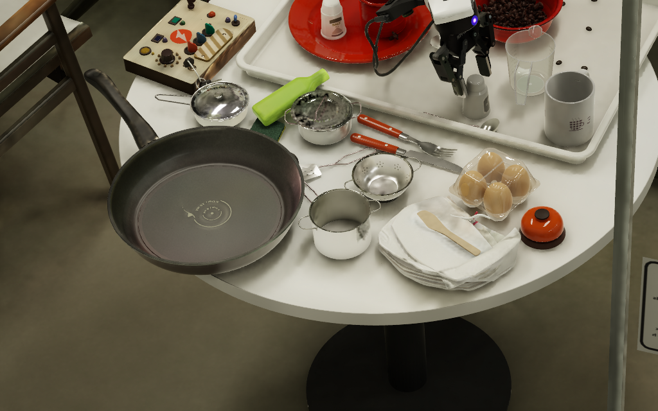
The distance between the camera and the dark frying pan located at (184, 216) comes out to 2.99 m.
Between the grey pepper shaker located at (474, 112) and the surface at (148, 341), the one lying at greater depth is the surface at (148, 341).
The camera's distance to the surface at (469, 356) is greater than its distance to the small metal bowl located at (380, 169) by 0.65 m.
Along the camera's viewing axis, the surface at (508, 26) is 3.22 m out.
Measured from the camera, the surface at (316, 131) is 3.06 m away.
